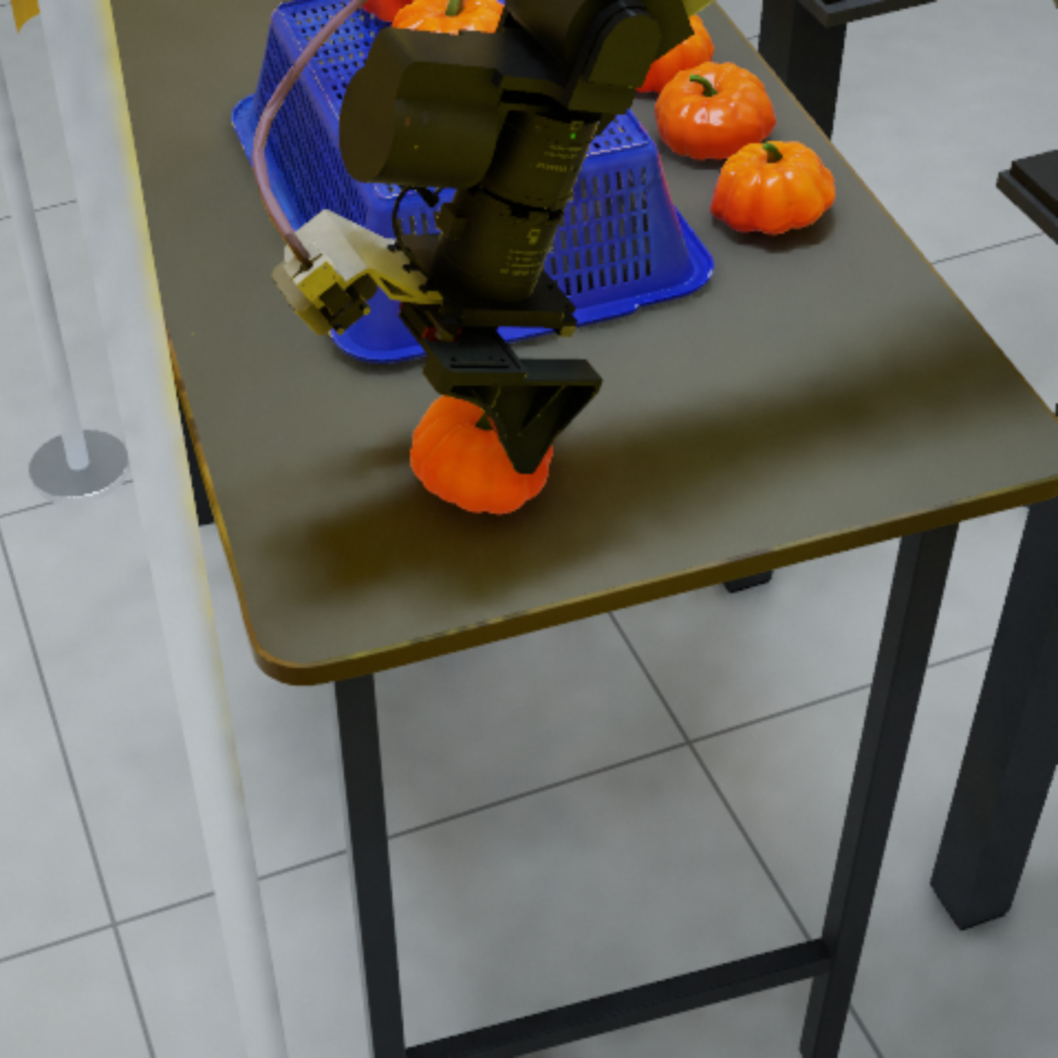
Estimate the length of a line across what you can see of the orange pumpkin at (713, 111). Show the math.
Actual size ≈ 7.7 cm
Edge pixels: (659, 128), (766, 95)
Size in pixels = √((766 - 659)² + (128 - 95)²) = 112 px
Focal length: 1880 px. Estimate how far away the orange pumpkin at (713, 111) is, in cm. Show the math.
Depth = focal length × actual size / size in pixels = 1880 × 7.7 / 112 = 129.2 cm
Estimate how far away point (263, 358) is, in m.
1.208
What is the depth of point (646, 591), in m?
1.049
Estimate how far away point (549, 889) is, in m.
1.783
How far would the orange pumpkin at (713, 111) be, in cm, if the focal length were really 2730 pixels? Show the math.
Depth = focal length × actual size / size in pixels = 2730 × 7.7 / 112 = 187.7 cm
